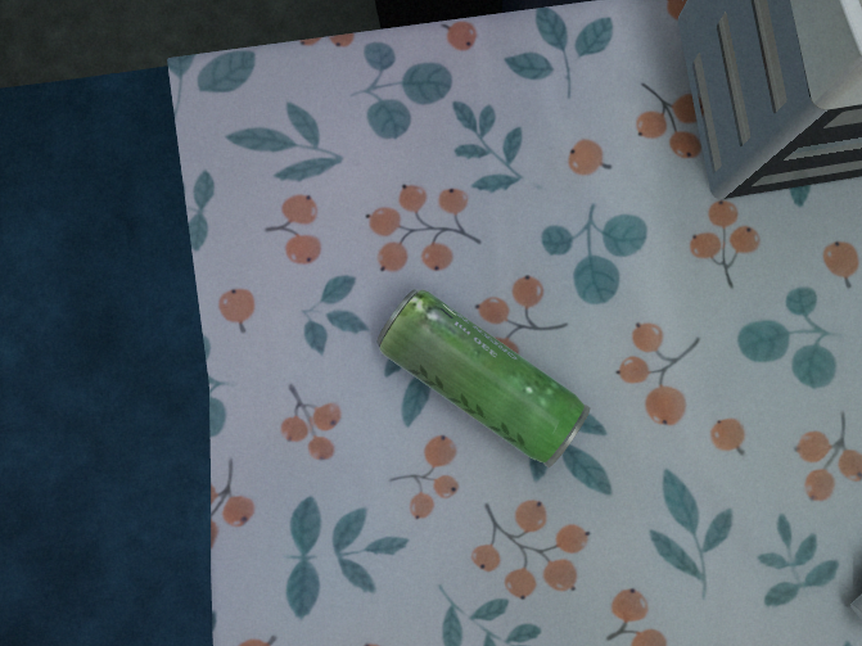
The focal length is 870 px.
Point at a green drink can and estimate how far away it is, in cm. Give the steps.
Position in the image: (439, 365)
Edges: (391, 313), (572, 440)
Size in the image = √((572 − 391)² + (440 − 313)²) = 221 px
Actual size ≈ 15.0 cm
Distance = focal length × actual size / size in the image = 870 × 15.0 / 221 = 59.0 cm
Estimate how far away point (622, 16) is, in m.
0.666
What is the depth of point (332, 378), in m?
0.639
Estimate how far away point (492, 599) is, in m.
0.630
